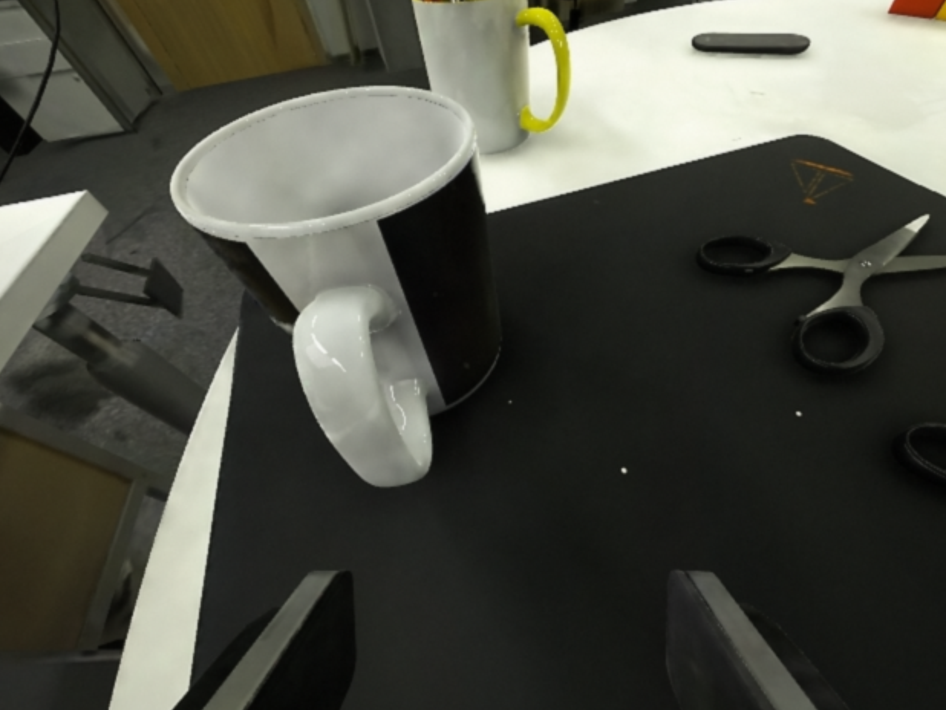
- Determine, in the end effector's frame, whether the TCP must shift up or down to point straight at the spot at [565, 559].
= down
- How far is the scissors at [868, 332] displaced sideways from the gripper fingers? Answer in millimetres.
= 160 right
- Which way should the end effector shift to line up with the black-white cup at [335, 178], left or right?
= left
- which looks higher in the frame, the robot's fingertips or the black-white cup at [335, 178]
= The black-white cup at [335, 178].
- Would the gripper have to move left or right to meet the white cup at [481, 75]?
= left
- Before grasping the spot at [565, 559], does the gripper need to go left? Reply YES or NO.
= NO.
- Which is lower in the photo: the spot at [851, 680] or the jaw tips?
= The spot at [851, 680].
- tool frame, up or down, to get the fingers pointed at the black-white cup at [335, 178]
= up
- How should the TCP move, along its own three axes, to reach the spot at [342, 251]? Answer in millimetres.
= 42 left; 70 up; 27 forward
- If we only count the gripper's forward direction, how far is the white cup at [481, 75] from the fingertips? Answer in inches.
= 8.6
